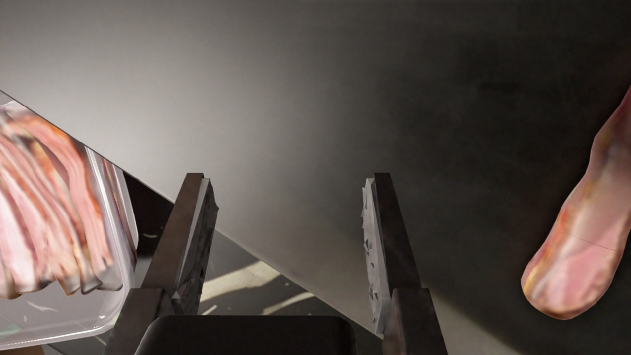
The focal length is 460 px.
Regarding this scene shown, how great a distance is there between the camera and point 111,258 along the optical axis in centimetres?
31.8

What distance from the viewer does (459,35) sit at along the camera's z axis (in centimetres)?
19.8

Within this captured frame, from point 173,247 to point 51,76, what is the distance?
16.3cm

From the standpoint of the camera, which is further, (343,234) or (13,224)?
(13,224)

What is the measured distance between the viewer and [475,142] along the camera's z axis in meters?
0.210

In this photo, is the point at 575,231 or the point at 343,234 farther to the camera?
the point at 343,234

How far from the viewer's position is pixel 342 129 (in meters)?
0.215

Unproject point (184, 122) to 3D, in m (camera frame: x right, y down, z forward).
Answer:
(-0.063, -0.027, 0.222)

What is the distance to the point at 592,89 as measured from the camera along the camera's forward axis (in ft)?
0.650

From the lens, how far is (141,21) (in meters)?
0.210

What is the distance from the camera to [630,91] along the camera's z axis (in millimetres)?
186

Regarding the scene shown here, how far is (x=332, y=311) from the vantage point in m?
0.374

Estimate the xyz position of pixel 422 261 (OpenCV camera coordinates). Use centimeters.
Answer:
(5.4, 4.2, 23.0)

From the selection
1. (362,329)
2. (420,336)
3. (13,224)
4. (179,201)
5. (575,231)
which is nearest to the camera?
(420,336)

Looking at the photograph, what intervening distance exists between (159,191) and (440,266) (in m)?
0.148

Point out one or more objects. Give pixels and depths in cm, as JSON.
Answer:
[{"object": "raw meat strip", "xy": [558, 290], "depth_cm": 20.7}]

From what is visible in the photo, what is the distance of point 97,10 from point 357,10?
119 millimetres

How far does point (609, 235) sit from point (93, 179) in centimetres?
29.2
